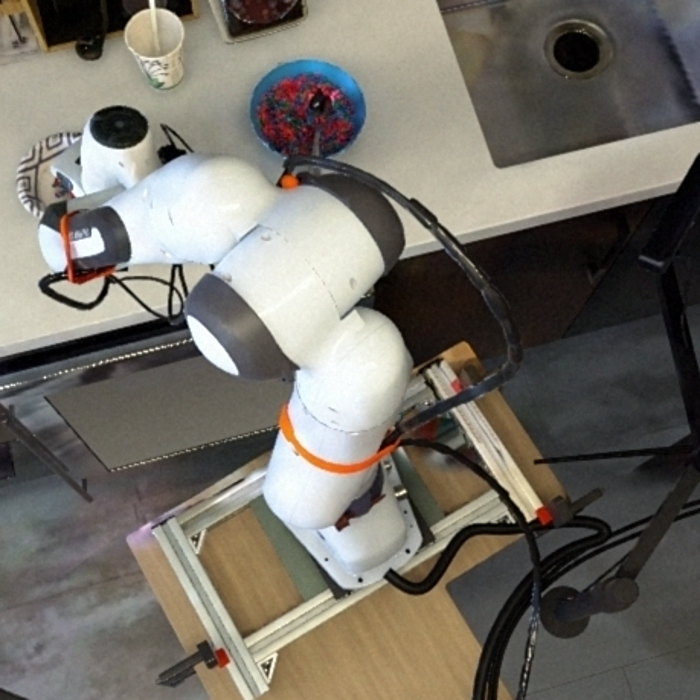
the blue bowl @ <272, 78> distance from lens = 5 ft
closest to lens, pixel <362, 208> or the patterned paper cup @ <173, 73> = pixel <362, 208>
pixel <340, 223> distance from the patterned paper cup @ <173, 73> = 3 ft
pixel <302, 626> distance from viewpoint = 5 ft
closer: pixel <496, 250> or pixel <305, 696> = pixel <305, 696>
nearest pick (pixel <16, 122>, pixel <104, 651>) = pixel <16, 122>
